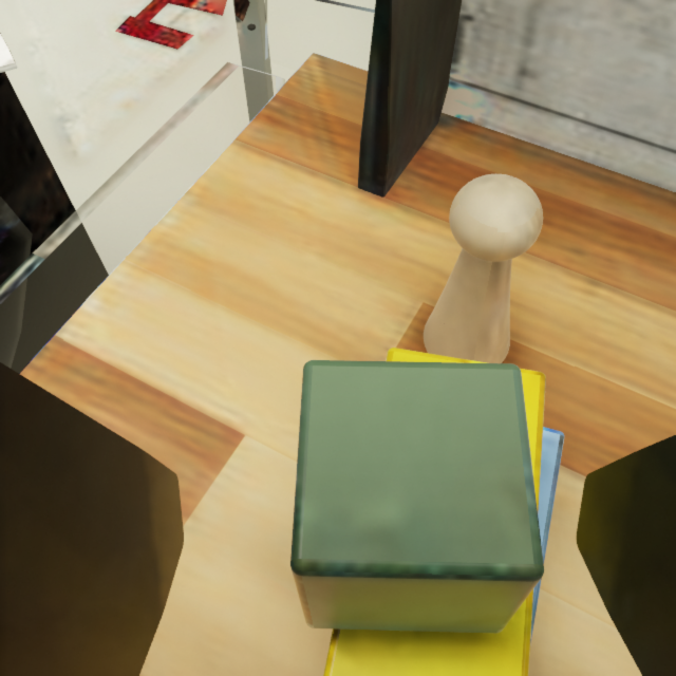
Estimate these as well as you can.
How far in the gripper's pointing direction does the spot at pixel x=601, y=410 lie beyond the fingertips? ~3.3 inches
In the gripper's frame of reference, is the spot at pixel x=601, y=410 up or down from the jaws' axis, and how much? 1.2 inches down
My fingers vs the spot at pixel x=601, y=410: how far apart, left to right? 2.5 inches right
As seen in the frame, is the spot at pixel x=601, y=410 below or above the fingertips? above
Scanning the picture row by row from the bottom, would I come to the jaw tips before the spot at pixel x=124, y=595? no
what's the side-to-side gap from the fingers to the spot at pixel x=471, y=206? 0.9 inches right
